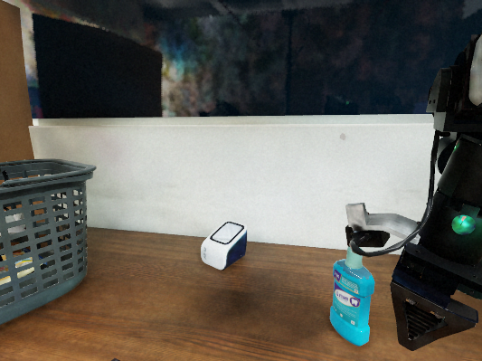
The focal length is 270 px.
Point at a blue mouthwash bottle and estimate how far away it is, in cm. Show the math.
Location: (357, 297)
Endpoints: (332, 295), (370, 297)
Size in pixels = sqrt((370 - 332)^2 + (297 - 295)^2) = 38 px
Real size ≈ 6.8 cm
Depth = focal length * real size / size in pixels = 270 * 6.8 / 38 = 48.3 cm
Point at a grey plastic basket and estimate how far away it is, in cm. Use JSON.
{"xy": [44, 286], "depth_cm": 59.8}
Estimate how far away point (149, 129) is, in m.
0.852
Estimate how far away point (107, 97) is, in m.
0.899
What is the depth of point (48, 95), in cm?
94.5
